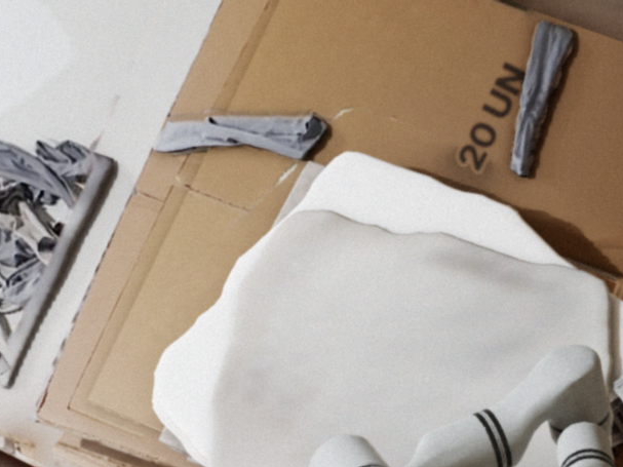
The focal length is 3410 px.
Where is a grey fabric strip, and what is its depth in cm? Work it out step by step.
Location: (298, 138)
Opposite edges: (158, 136), (323, 136)
Size in pixels = 323 - 158 = 165 px
Actual size ≈ 20.7 cm
Depth = focal length · actual size / size in pixels = 3410 · 20.7 / 165 = 427.8 cm
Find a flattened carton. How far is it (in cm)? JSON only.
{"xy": [93, 321], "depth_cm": 419.5}
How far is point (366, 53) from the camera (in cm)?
432.0
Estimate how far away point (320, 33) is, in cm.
433.8
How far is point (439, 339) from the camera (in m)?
4.054
